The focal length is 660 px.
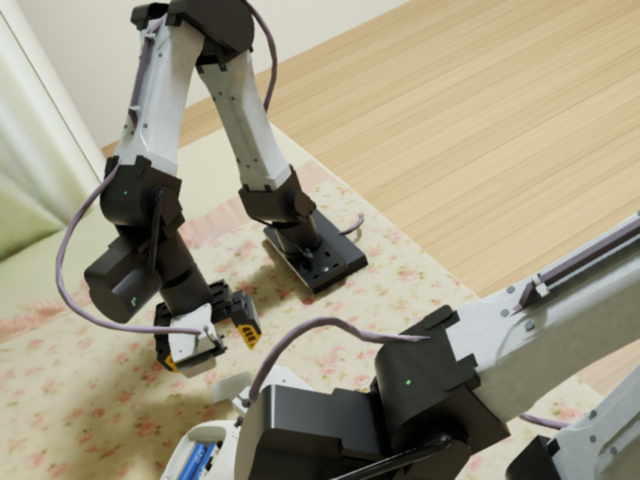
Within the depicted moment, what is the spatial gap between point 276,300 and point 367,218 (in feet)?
0.71

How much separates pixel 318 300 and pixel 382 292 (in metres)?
0.10

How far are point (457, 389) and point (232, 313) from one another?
480 millimetres

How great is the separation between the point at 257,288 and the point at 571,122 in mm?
1443

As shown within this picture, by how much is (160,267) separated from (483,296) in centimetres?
101.6

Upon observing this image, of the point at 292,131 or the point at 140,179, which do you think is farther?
the point at 292,131

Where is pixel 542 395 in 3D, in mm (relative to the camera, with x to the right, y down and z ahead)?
(132, 92, 390)

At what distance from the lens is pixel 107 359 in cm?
101.0

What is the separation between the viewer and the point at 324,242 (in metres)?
1.04

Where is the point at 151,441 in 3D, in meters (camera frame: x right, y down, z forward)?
(-0.220, 0.262, 0.855)

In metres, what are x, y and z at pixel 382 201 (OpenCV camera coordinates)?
(0.196, -0.121, 2.051)

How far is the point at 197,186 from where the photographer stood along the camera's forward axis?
4.464 ft

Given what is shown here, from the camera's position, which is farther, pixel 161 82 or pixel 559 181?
pixel 559 181

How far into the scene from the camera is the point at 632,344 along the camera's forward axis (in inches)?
53.63

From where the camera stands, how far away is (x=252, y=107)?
0.89m

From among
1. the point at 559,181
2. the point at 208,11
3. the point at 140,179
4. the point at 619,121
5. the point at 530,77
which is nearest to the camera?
the point at 140,179

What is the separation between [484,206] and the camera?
1878 millimetres

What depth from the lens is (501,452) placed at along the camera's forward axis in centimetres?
70.5

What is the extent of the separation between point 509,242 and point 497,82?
37.51 inches

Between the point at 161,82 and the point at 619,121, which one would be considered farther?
the point at 619,121

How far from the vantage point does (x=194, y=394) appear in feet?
2.96

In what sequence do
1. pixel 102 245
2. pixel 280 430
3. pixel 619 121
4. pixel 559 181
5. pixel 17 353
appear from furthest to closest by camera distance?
pixel 619 121, pixel 559 181, pixel 102 245, pixel 17 353, pixel 280 430

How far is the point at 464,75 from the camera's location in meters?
2.57
